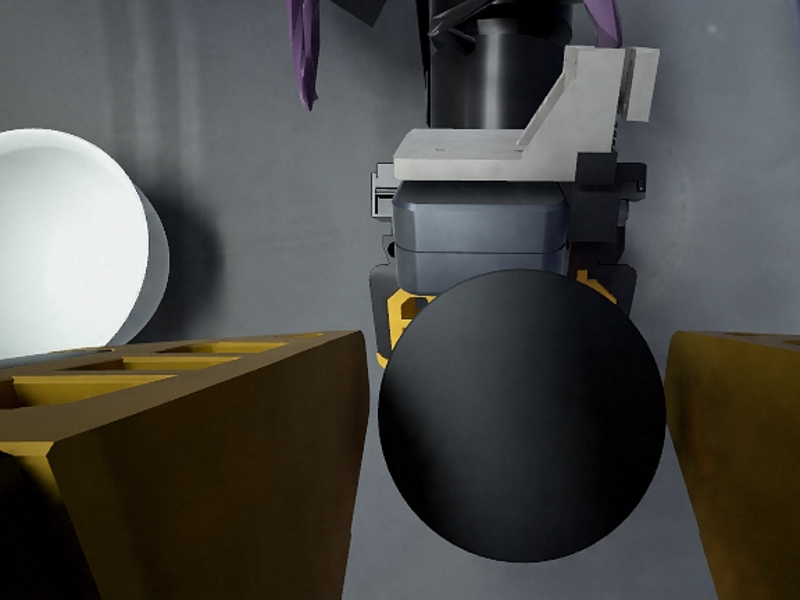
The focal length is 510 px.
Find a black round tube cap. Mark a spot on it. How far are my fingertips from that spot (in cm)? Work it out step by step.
Where the fingertips would meet: pixel (518, 359), depth ≈ 8.3 cm
Black round tube cap: pixel (535, 438), depth ≈ 7.3 cm
Forward = object depth − fingertip depth = 7.3 − 8.3 = -1.0 cm
Right of the fingertips ≈ 0.2 cm
Down from the fingertips ≈ 1.0 cm
Straight-line distance = √(forward² + right² + down²) = √((-1.0)² + 0.2² + 1.0²) = 1.4 cm
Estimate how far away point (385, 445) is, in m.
0.073
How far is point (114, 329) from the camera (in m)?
0.214
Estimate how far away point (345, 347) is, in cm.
6.8
